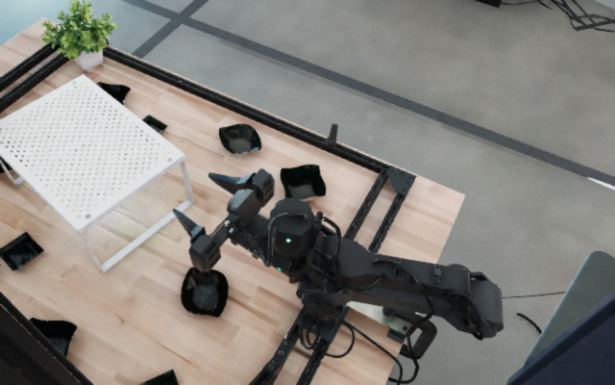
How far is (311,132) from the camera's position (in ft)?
3.959

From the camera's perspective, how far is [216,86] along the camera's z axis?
2401mm

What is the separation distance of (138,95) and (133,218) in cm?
36.4

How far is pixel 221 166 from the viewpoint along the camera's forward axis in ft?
3.707

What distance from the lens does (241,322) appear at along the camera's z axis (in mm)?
918

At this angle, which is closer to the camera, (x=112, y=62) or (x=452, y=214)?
(x=452, y=214)

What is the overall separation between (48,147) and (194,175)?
0.292m

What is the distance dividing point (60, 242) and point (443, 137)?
171.8 centimetres

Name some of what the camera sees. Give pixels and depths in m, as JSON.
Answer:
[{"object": "green plant", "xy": [84, 37], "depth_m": 1.197}, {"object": "white perforated shelf stand", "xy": [127, 193], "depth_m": 0.885}]

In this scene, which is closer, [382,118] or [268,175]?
[268,175]

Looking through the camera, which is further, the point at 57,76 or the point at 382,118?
the point at 382,118

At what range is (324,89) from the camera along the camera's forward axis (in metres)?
2.424

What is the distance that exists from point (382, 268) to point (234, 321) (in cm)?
32.1

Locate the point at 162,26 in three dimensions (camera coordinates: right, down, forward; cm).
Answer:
(-75.0, -86.0, 265.0)

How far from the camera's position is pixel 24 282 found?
94.3cm

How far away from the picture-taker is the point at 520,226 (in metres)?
2.010

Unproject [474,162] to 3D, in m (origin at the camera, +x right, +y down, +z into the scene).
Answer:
(0.718, -0.130, 2.200)

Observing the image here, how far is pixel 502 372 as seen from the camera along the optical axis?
1.660 metres
